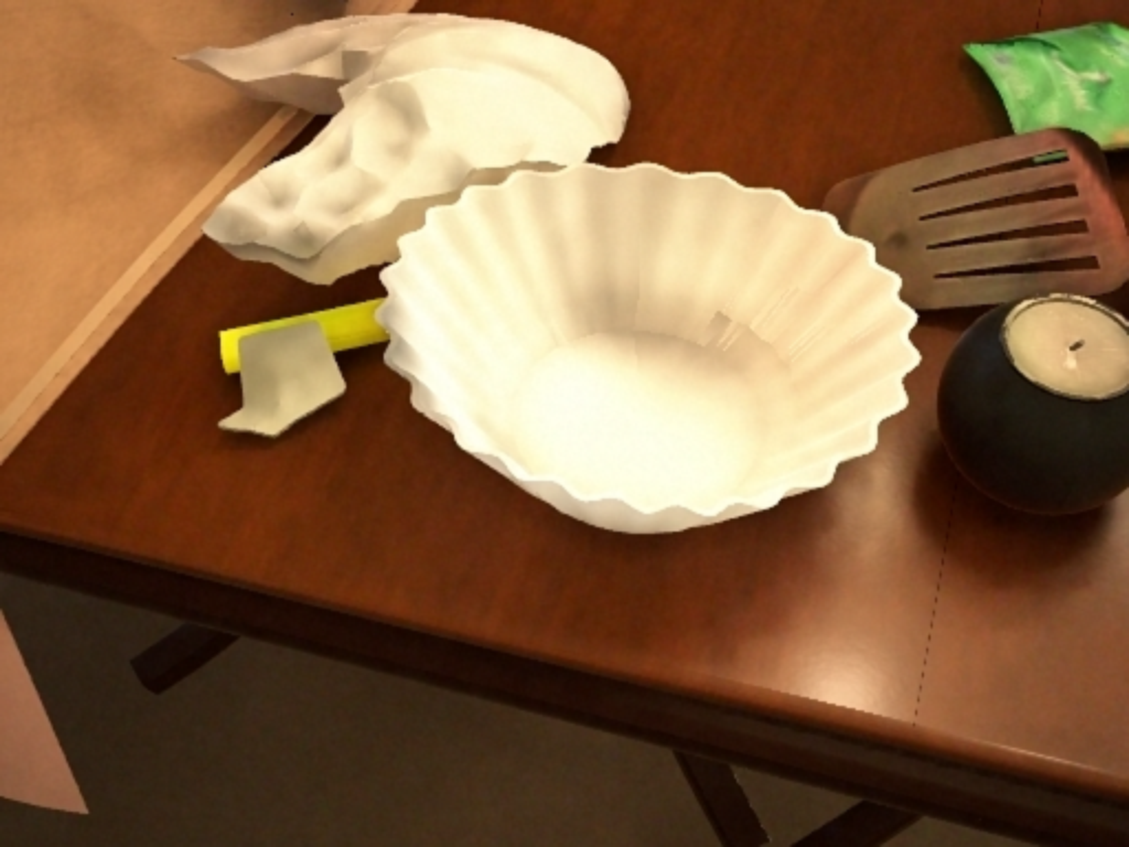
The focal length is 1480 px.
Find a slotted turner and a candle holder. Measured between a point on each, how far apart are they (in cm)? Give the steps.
Slotted turner: pixel (880, 201), depth ≈ 53.0 cm
Candle holder: pixel (1026, 413), depth ≈ 42.5 cm
Gap across the image ≈ 7.9 cm
Depth gap = 53.0 − 42.5 = 10.5 cm
Straight-line distance = √(gap across the image² + depth gap²) = √(7.9² + 10.5²) = 13.1 cm
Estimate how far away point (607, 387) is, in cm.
49.5
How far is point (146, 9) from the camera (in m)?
0.622
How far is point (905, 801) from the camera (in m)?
0.422
